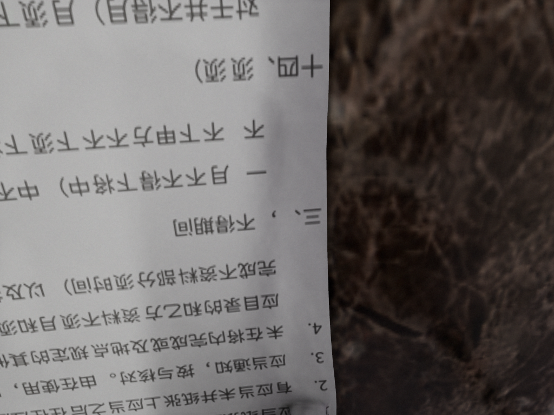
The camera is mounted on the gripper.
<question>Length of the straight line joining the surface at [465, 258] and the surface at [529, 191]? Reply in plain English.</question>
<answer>The distance from the surface at [465, 258] to the surface at [529, 191] is 1.7 centimeters.</answer>
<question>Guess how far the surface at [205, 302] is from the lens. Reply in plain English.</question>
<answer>The surface at [205, 302] lies at roughly 7.2 centimeters from the camera.</answer>
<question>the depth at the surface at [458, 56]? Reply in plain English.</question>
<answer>Along the camera's viewing axis, the surface at [458, 56] is 6.2 centimeters out.</answer>
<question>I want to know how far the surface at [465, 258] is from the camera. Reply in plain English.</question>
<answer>The depth of the surface at [465, 258] is 7.8 centimeters.</answer>
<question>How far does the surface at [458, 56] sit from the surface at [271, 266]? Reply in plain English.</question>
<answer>The actual distance between the surface at [271, 266] and the surface at [458, 56] is close to 4.6 centimeters.</answer>
